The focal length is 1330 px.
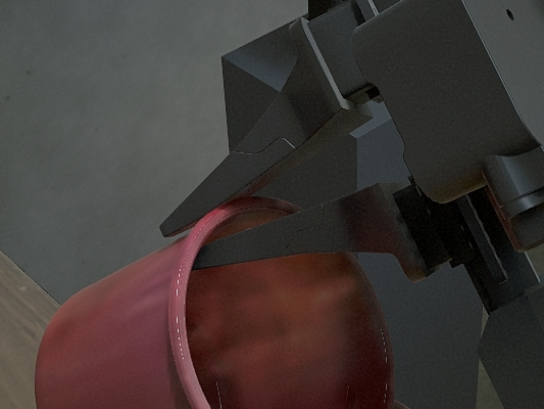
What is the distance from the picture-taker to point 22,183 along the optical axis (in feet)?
4.845

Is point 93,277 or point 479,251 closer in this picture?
point 479,251

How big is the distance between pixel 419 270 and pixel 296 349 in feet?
0.328

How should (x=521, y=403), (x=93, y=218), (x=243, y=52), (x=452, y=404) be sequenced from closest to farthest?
(x=521, y=403) < (x=243, y=52) < (x=452, y=404) < (x=93, y=218)

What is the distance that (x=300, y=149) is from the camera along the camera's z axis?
1.275 ft

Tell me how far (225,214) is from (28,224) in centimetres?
114.6

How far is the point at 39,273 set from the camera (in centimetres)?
155.8

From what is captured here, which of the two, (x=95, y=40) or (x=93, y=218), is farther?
(x=93, y=218)

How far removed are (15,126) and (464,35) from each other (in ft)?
3.856

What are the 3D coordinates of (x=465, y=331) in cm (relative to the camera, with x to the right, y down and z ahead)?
(15.9, 10.4, 108.9)

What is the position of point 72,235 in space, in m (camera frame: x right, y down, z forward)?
(-0.234, 0.037, 1.565)

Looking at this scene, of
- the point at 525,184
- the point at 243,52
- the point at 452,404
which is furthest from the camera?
the point at 452,404

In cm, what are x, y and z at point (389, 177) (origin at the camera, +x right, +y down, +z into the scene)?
(8.1, -1.9, 91.4)

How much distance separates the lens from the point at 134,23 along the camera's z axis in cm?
147.2

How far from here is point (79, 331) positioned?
0.411 metres

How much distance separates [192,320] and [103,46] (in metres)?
1.024

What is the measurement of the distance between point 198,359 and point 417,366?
2.009 feet

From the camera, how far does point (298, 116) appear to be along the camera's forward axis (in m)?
0.378

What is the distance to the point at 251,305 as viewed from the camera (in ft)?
1.495

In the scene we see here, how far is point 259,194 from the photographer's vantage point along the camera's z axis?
3.282 ft

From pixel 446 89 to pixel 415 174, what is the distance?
22 mm

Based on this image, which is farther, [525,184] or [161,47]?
[161,47]

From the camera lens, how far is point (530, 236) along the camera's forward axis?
0.312 meters
